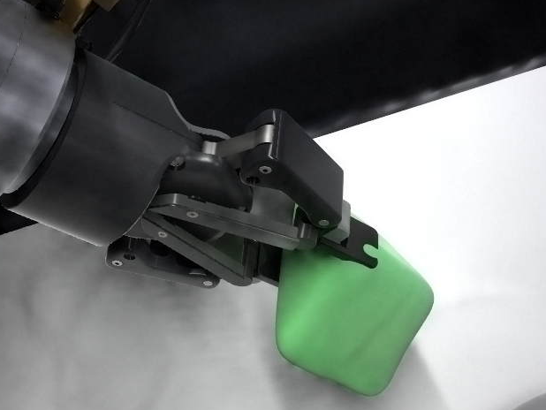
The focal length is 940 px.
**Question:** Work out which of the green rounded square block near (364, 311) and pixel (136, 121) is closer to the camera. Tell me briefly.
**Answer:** pixel (136, 121)

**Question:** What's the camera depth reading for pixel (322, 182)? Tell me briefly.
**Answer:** The camera is 41.0 centimetres from pixel (322, 182).

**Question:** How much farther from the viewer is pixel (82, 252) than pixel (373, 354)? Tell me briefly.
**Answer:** Something like 13.6 centimetres.

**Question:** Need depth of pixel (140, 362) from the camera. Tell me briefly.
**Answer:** Roughly 57.6 centimetres.

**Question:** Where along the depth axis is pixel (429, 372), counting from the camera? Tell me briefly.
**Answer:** The depth is 56.3 centimetres.

